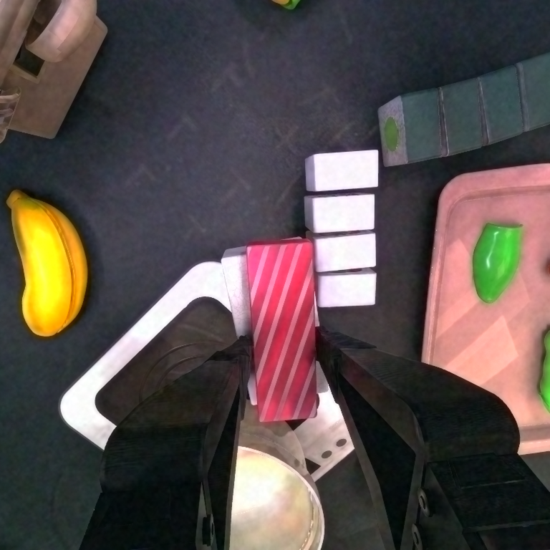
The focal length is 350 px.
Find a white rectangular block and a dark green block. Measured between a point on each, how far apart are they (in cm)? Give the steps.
White rectangular block: at (360, 212), depth ≈ 20.2 cm
Dark green block: at (498, 114), depth ≈ 19.2 cm
Difference across the image ≈ 9.0 cm
Depth difference = 20.2 - 19.2 = 1.0 cm
Distance = √(difference across the image² + depth difference²) = √(9.0² + 1.0²) = 9.1 cm
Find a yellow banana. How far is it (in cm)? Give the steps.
Location: (49, 304)
Opposite edges: (42, 201), (61, 330)
Size in the image = √((61 - 42)² + (330 - 201)²) = 130 px
Real size ≈ 8.2 cm
Depth = focal length × real size / size in the image = 350 × 8.2 / 130 = 22.1 cm
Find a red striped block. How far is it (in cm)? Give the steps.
Location: (288, 360)
Opposite edges: (252, 332), (314, 327)
Size in the image = √((314 - 252)² + (332 - 327)²) = 62 px
Real size ≈ 2.5 cm
Depth = focal length × real size / size in the image = 350 × 2.5 / 62 = 14.1 cm
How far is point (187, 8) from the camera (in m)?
0.20
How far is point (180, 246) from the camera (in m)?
0.24
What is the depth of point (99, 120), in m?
0.22
